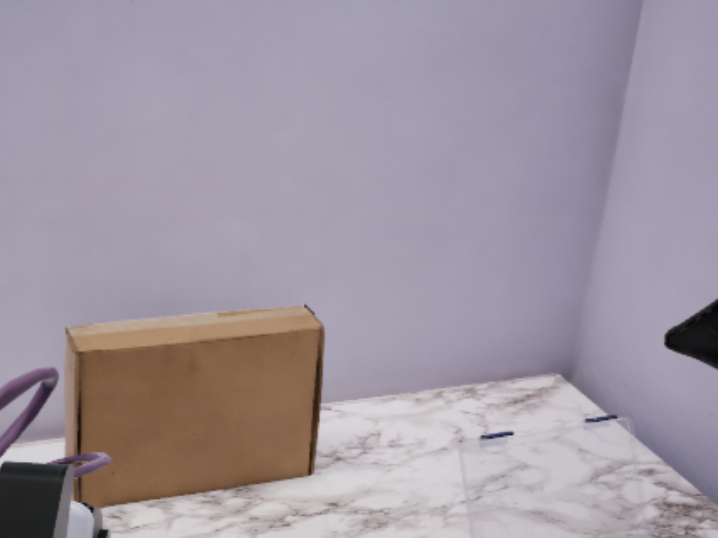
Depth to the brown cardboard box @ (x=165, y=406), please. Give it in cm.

Approx. 114 cm.

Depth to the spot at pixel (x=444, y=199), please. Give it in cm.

Approx. 137 cm.

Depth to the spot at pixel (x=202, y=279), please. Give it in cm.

Approx. 128 cm.

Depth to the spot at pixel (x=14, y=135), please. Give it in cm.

Approx. 113 cm.

